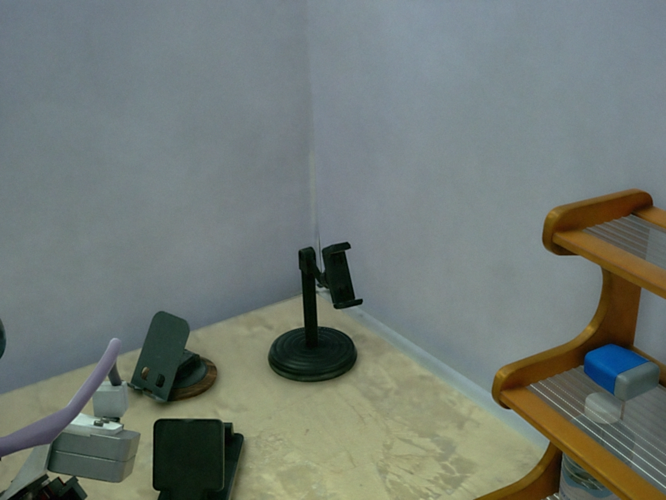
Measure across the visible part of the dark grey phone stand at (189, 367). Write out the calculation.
Actual size ≈ 9.8 cm
Edges: (141, 348), (216, 378)
Size in pixels = √((216 - 141)² + (378 - 348)²) = 81 px
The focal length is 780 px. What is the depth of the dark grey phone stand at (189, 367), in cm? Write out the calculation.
Depth = focal length × actual size / size in pixels = 780 × 9.8 / 81 = 94.4 cm
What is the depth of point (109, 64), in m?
0.939
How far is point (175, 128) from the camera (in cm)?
101.1
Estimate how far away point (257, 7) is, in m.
1.018
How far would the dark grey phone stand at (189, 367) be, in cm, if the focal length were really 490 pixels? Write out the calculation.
Depth = focal length × actual size / size in pixels = 490 × 9.8 / 81 = 59.3 cm
